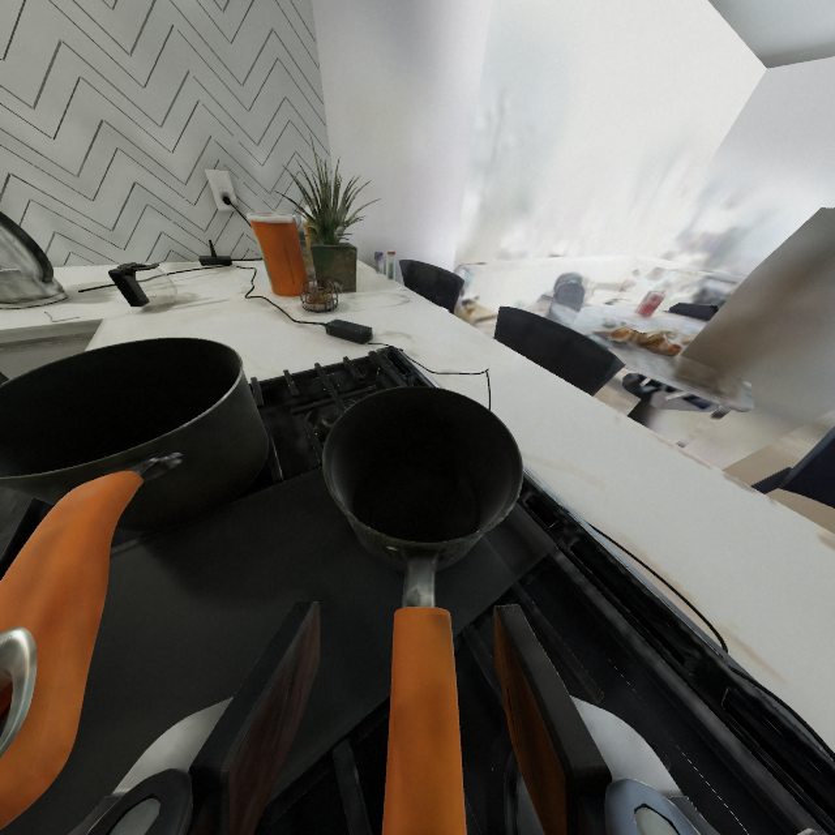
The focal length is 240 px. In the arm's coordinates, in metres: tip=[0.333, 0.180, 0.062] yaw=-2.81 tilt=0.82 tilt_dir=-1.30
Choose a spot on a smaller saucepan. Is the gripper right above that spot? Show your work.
Smaller saucepan: pixel (401, 462)
Where the gripper would land: (404, 636)
Offset right in the image ≈ -0.009 m
Offset up in the image ≈ 0.185 m
Image right, in the arm's axes = (cos(yaw), sin(yaw)) = (cos(-2.81), sin(-2.81)) = (-0.946, -0.326)
Image up, in the arm's axes = (-sin(yaw), cos(yaw)) = (0.326, -0.946)
Move = offset right × image right + offset up × image up = -0.009 × (-0.946, -0.326) + 0.185 × (0.326, -0.946) = (0.069, -0.172) m
Target = tip + move = (0.333, 0.180) + (0.069, -0.172) = (0.402, 0.008) m
Length of the move = √(0.069² + (-0.172)²) = 0.185 m
Lined up (within 0.02 m)? 0.185 ≥ 0.02, so no
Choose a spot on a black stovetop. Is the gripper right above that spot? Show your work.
Black stovetop: pixel (707, 719)
Where the gripper would land: (404, 636)
Offset right in the image ≈ 0.235 m
Offset up in the image ≈ -0.033 m
Image right, in the arm's axes = (cos(yaw), sin(yaw)) = (cos(-2.81), sin(-2.81)) = (-0.946, -0.326)
Image up, in the arm's axes = (-sin(yaw), cos(yaw)) = (0.326, -0.946)
Move = offset right × image right + offset up × image up = 0.235 × (-0.946, -0.326) + (-0.033) × (0.326, -0.946) = (-0.233, -0.045) m
Target = tip + move = (0.333, 0.180) + (-0.233, -0.045) = (0.100, 0.135) m
Length of the move = √((-0.233)² + (-0.045)²) = 0.237 m
Lined up (within 0.02 m)? 0.237 ≥ 0.02, so no
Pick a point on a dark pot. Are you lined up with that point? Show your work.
Dark pot: pixel (153, 431)
Where the gripper would land: (404, 636)
Offset right in the image ≈ -0.334 m
Offset up in the image ≈ 0.205 m
Image right, in the arm's axes = (cos(yaw), sin(yaw)) = (cos(-2.81), sin(-2.81)) = (-0.946, -0.326)
Image up, in the arm's axes = (-sin(yaw), cos(yaw)) = (0.326, -0.946)
Move = offset right × image right + offset up × image up = -0.334 × (-0.946, -0.326) + 0.205 × (0.326, -0.946) = (0.383, -0.085) m
Target = tip + move = (0.333, 0.180) + (0.383, -0.085) = (0.716, 0.095) m
Length of the move = √(0.383² + (-0.085)²) = 0.392 m
Lined up (within 0.02 m)? 0.392 ≥ 0.02, so no
